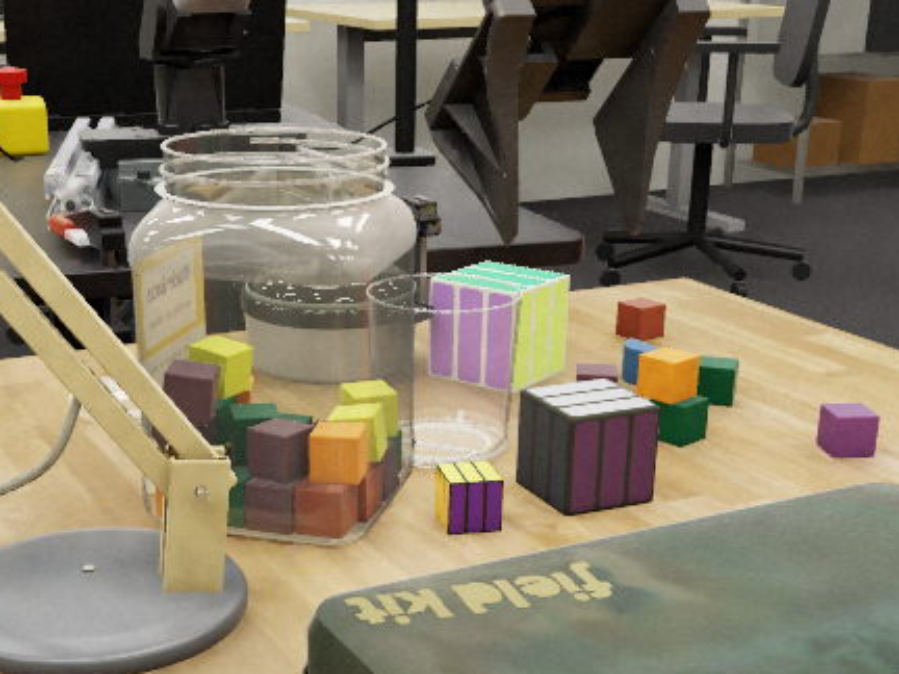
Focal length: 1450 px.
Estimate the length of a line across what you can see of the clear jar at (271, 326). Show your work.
True size ≈ 22.4 cm
Edges: (271, 127), (271, 538)
Size in the image = 538 - 127 = 411 px
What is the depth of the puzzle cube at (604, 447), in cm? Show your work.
True size ≈ 7.5 cm
Edges: (518, 447), (657, 447)
Size in the image = 657 - 518 = 139 px
Depth = focal length × true size / size in the image = 1450 × 7.5 / 139 = 78.2 cm
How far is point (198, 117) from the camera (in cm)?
127.6
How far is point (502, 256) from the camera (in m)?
1.222
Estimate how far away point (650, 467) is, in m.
0.776
